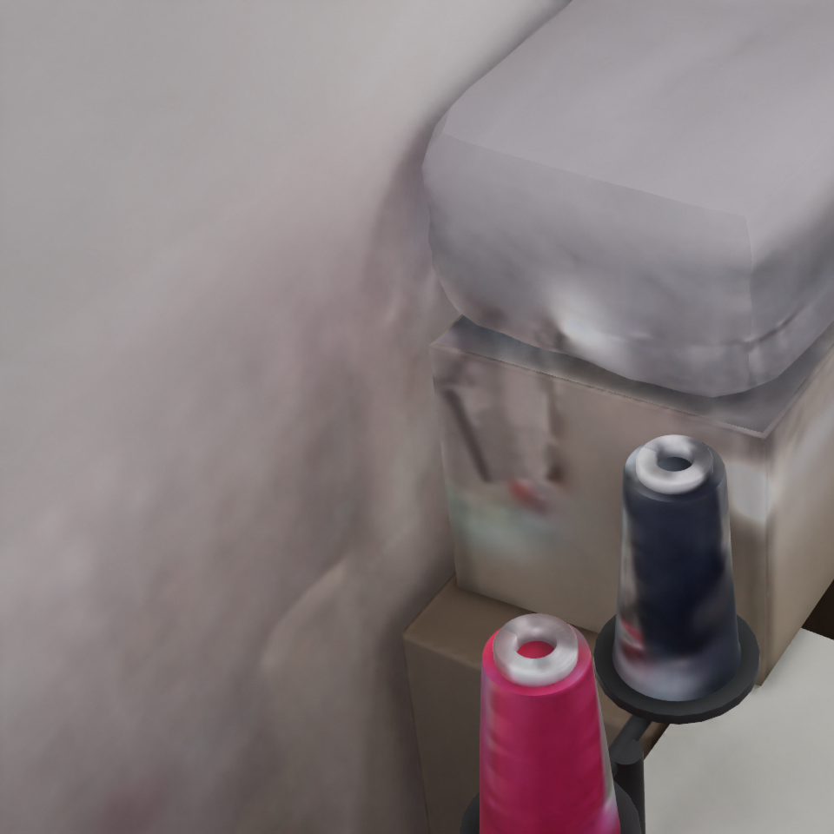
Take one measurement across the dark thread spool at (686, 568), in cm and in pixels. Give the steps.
Real size: about 5.2 cm
Edges: (618, 568), (732, 568)
Apparent size = 732 - 618 = 114 px
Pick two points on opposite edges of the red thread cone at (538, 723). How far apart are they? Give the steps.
Real size: about 5.1 cm
Edges: (480, 723), (603, 723)
Apparent size = 603 - 480 = 123 px
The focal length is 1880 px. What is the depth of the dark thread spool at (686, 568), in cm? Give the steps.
Distance = focal length * real size / apparent size = 1880 * 5.2 / 114 = 85.8 cm
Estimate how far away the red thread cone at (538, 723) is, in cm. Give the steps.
Distance = focal length * real size / apparent size = 1880 * 5.1 / 123 = 78.0 cm
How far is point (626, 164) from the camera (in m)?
0.89
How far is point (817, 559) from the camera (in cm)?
104.5
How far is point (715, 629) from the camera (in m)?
0.86
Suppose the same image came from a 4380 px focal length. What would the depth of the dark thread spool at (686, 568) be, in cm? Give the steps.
Distance = focal length * real size / apparent size = 4380 * 5.2 / 114 = 199.8 cm
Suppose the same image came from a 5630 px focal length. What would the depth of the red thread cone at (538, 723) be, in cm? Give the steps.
Distance = focal length * real size / apparent size = 5630 * 5.1 / 123 = 233.4 cm
